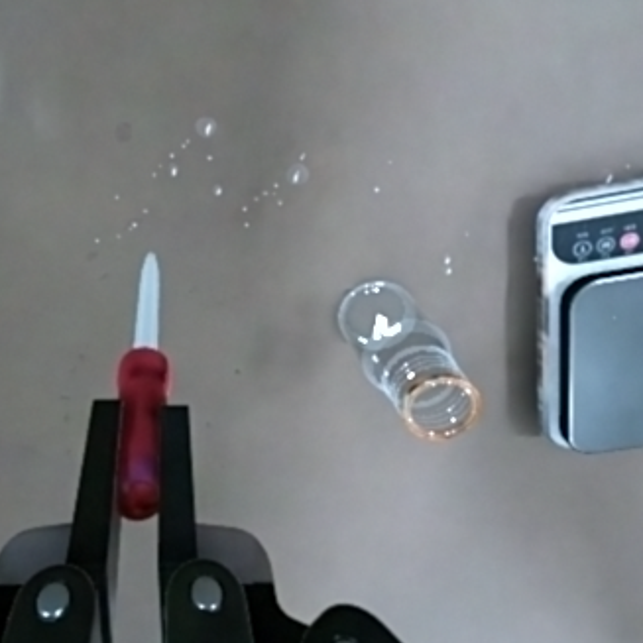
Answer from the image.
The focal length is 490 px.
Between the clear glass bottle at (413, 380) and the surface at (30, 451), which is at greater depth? The surface at (30, 451)
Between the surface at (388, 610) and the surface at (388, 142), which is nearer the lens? The surface at (388, 142)
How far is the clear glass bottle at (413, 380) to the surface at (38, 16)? 31.2 cm
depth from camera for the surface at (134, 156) 29.6 cm
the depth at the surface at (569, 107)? 35.9 cm
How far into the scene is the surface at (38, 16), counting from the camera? 22.9 cm
